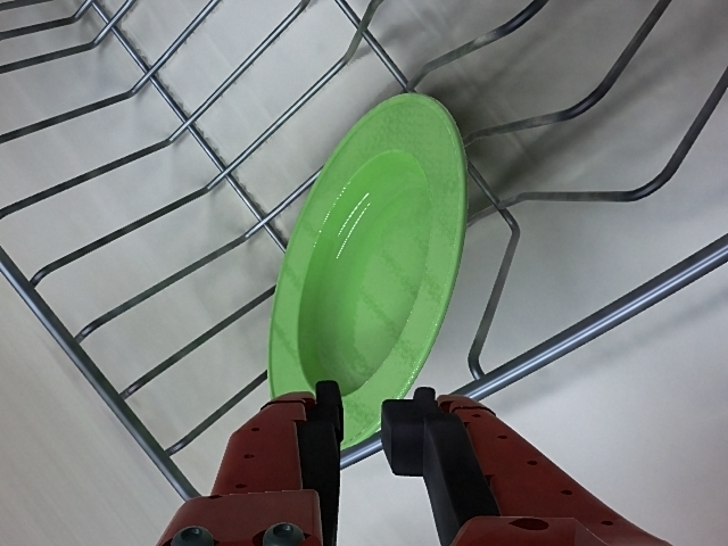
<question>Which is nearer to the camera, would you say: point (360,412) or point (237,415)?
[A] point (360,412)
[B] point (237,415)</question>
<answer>[A] point (360,412)</answer>
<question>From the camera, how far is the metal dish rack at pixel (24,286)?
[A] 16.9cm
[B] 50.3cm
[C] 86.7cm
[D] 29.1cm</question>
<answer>[D] 29.1cm</answer>
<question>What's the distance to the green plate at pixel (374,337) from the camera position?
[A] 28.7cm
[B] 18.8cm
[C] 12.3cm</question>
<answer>[A] 28.7cm</answer>
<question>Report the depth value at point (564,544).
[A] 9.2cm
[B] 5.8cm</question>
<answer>[A] 9.2cm</answer>
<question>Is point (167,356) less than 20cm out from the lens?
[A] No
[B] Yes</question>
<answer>[A] No</answer>
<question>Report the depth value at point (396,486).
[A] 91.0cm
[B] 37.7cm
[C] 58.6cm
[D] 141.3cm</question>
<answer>[B] 37.7cm</answer>
